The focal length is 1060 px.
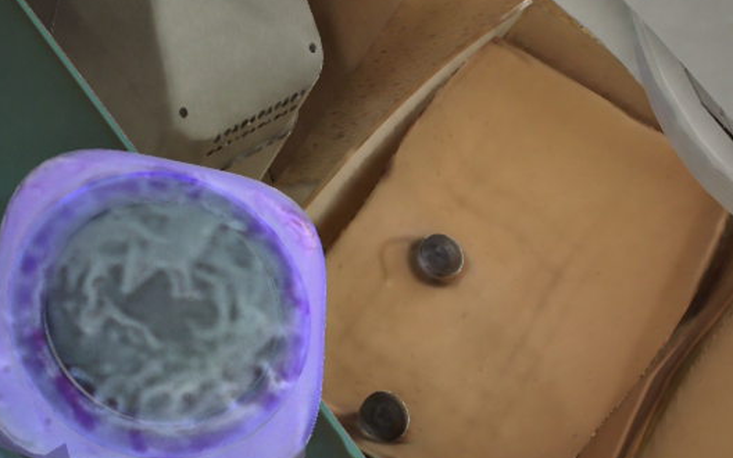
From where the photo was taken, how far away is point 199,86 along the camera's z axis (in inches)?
42.72

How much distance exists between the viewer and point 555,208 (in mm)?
1133

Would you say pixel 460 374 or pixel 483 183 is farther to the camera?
pixel 483 183

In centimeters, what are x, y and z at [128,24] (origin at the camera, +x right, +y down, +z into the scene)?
(-24.2, -20.9, 106.8)

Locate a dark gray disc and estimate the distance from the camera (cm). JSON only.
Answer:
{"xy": [446, 256], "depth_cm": 102.4}

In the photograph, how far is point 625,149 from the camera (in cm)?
111.5

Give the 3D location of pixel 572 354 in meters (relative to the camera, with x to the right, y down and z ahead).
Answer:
(0.204, 0.125, 1.055)

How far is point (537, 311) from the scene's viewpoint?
1106mm

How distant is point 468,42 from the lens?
1055 mm

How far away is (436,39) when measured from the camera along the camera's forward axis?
48.63 inches

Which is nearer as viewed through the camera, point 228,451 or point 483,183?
point 228,451

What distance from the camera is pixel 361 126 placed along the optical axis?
1404mm

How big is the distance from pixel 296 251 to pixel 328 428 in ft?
0.418

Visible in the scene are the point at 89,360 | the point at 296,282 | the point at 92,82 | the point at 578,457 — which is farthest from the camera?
the point at 92,82

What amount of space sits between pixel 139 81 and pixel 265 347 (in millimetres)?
688

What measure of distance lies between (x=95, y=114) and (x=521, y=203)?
0.630 meters

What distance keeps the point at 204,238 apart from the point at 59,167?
0.228ft

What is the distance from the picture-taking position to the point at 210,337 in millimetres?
445
